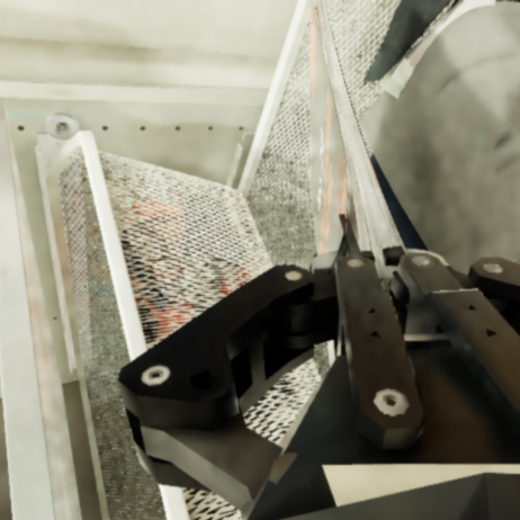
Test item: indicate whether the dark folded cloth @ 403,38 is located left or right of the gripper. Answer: right
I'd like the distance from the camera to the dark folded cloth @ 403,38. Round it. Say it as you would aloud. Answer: thirty-five centimetres
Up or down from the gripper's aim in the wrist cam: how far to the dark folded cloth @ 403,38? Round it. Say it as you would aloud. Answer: up: six centimetres
